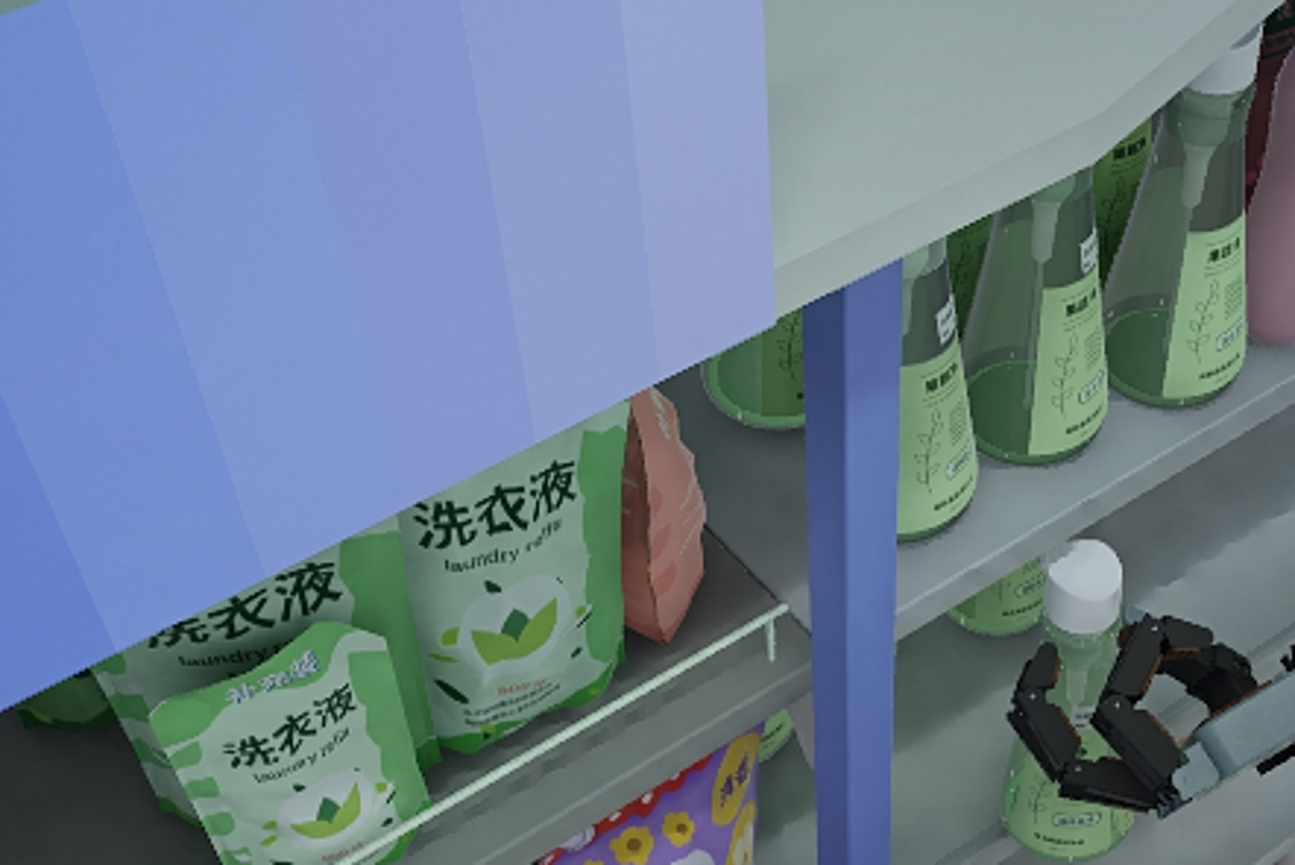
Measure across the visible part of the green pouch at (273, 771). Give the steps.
Real span ≈ 9.2 cm
Edge pixels: (196, 811), (401, 706)
Apparent span = sqrt((401 - 196)^2 + (811 - 706)^2) = 230 px
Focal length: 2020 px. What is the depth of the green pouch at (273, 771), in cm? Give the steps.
Depth = focal length * real span / apparent span = 2020 * 9.2 / 230 = 80.8 cm
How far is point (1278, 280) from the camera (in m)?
1.113
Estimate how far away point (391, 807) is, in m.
0.887
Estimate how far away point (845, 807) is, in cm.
104.1
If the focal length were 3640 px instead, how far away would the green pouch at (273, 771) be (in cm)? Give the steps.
Depth = focal length * real span / apparent span = 3640 * 9.2 / 230 = 145.6 cm
